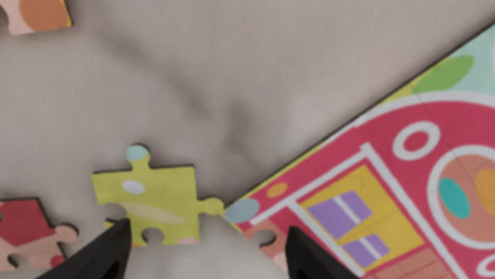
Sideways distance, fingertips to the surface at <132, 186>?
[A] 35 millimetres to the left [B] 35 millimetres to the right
A
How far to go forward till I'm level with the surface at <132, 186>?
15 millimetres.
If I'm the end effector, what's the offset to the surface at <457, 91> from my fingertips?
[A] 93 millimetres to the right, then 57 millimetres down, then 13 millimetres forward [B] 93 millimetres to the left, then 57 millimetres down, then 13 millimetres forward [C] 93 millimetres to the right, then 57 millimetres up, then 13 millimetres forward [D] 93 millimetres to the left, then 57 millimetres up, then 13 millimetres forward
C
